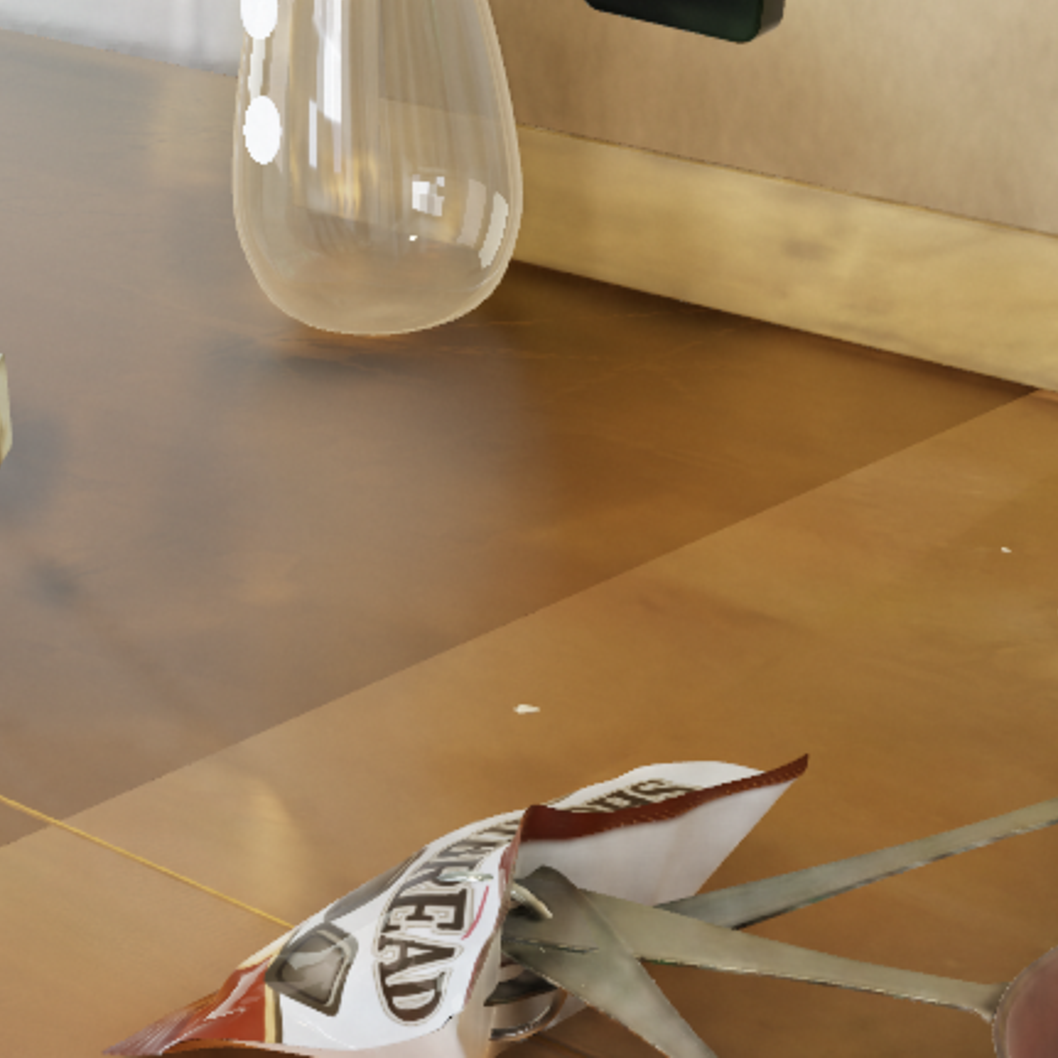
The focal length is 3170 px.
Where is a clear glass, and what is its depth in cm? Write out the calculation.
Position in the image: (376, 74)
Edge pixels: (233, 143), (517, 143)
Span in pixels = 517 − 233 = 284 px
Real span ≈ 7.6 cm
Distance from the camera = focal length × real span ÷ span in pixels = 3170 × 7.6 ÷ 284 = 84.8 cm
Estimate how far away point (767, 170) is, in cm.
87.4
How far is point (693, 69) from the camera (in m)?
0.89
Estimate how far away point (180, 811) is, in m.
0.60
